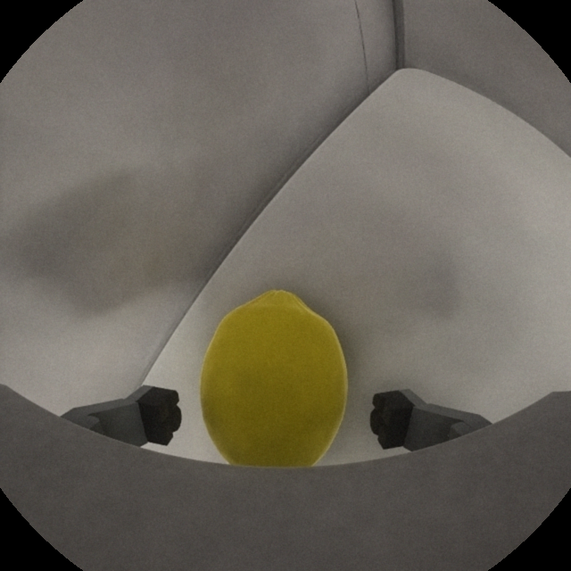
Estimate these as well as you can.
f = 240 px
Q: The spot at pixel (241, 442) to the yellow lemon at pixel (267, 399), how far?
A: About 1.9 cm.
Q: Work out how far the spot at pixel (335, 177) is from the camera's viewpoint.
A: Depth: 15.1 cm.
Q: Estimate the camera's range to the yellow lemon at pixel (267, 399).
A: 6.8 cm.
